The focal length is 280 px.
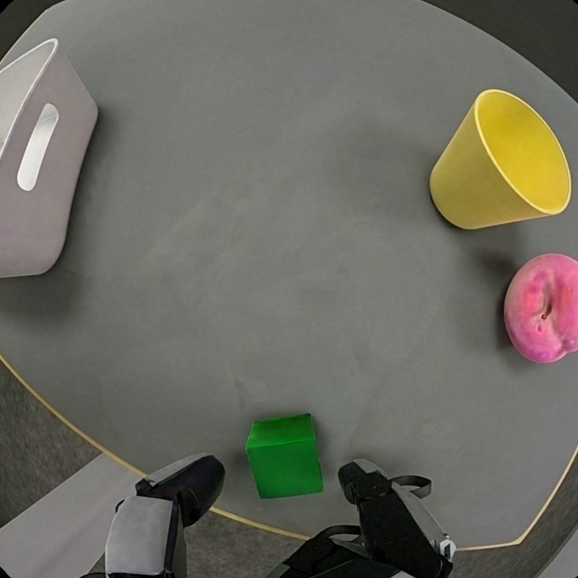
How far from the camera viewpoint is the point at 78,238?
0.183 meters

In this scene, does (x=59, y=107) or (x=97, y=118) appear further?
(x=97, y=118)

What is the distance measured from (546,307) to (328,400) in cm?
16.0

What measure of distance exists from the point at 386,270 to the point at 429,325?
4.9cm

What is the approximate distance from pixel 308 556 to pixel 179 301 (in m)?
0.167

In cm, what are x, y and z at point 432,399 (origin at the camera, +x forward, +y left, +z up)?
(17.1, -10.3, -8.0)

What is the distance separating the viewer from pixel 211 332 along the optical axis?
6.97 inches

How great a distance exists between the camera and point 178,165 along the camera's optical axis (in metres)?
0.184

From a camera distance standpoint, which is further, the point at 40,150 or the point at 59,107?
the point at 40,150

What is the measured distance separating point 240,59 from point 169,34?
115 millimetres

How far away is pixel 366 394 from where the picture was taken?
0.173 meters

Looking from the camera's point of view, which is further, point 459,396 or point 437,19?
point 437,19

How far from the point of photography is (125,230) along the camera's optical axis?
18.2 cm

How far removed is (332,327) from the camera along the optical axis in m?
0.176

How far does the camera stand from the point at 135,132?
0.614 feet

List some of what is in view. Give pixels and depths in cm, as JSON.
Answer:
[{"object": "green cube", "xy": [280, 474], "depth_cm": 13.4}, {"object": "pink peach", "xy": [551, 321], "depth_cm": 11.8}, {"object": "yellow cup", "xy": [508, 135], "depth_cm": 12.5}]

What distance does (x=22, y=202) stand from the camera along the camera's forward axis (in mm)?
122

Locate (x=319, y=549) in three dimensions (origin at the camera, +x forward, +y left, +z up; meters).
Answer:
(0.083, -0.013, -0.115)
